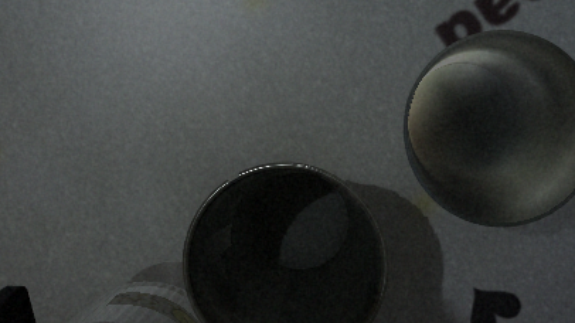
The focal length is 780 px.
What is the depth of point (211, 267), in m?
0.330
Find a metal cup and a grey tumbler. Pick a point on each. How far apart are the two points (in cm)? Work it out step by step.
Metal cup: at (299, 301), depth: about 36.1 cm
Grey tumbler: at (477, 126), depth: about 40.0 cm
Gap across the image: about 11.9 cm
Depth gap = 40.0 - 36.1 = 3.9 cm
Total distance = sqrt(gap across the image^2 + depth gap^2) = sqrt(11.9^2 + 3.9^2) = 12.5 cm
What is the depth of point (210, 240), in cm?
32.9
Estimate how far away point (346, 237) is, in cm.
39.9
